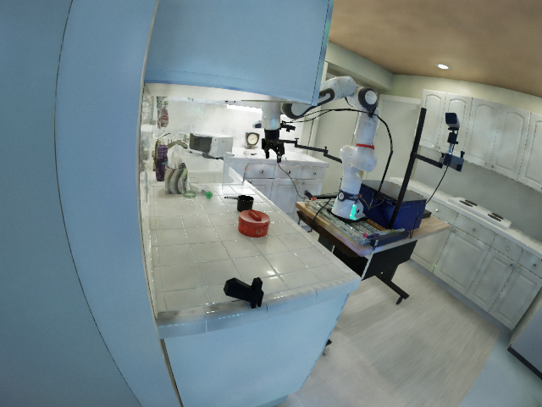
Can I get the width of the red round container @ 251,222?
Around 12.0 centimeters.

